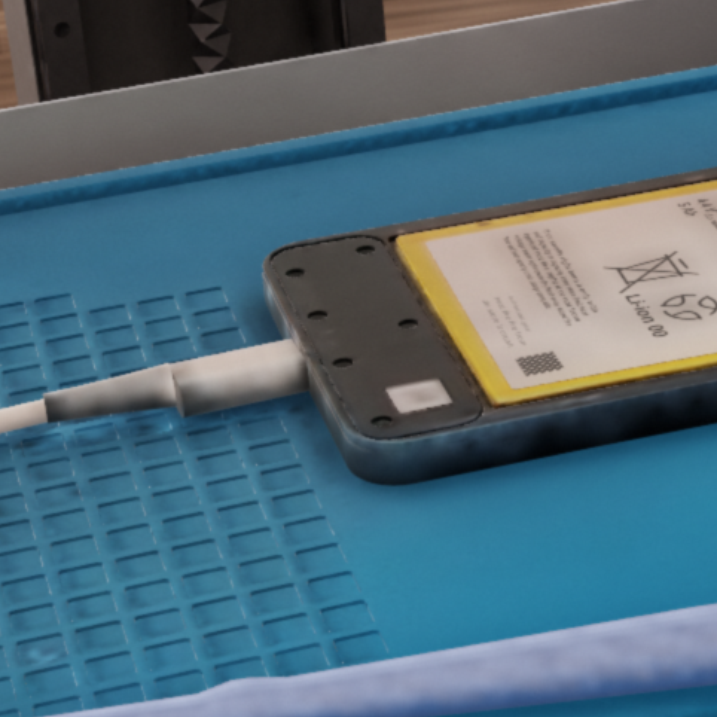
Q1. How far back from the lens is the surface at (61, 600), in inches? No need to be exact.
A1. About 16 in

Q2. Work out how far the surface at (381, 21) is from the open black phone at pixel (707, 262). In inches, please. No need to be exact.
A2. About 24 in

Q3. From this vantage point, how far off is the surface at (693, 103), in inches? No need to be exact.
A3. About 21 in

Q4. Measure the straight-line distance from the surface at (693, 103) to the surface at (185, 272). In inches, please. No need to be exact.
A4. About 4 in

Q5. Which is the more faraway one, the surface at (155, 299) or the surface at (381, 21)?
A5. The surface at (381, 21)

